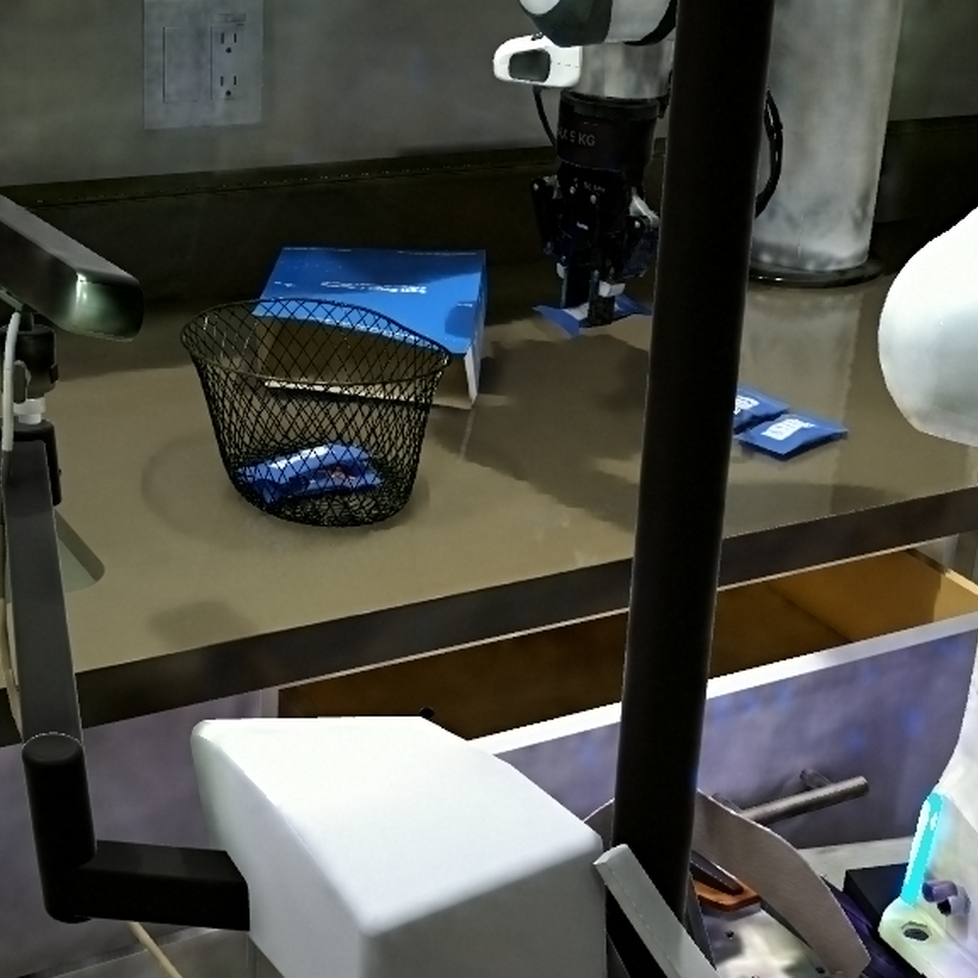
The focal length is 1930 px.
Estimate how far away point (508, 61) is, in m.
1.418
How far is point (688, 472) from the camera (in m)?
0.638
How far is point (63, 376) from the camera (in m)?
1.548
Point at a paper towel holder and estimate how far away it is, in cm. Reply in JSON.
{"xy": [780, 275], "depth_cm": 190.3}
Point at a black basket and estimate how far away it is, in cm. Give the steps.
Position in the image: (321, 522)
Edges: (198, 375), (422, 443)
Span in the image = sqrt((422 - 198)**2 + (443 - 375)**2) = 234 px
True span ~ 15.8 cm
Distance from the camera = focal length * true span / span in the image = 1930 * 15.8 / 234 = 130.3 cm
